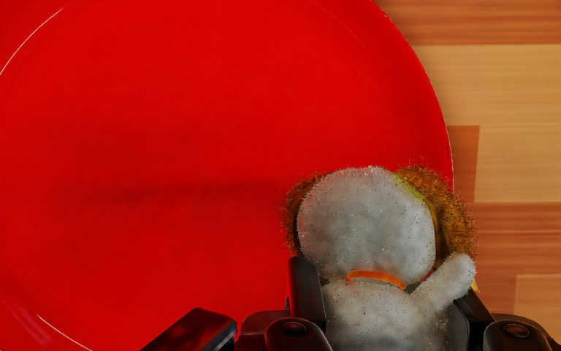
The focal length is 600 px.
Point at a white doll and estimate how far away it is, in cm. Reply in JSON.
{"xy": [371, 254], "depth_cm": 14.1}
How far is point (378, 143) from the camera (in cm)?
22.3
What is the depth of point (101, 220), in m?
0.228
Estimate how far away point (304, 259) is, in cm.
15.9
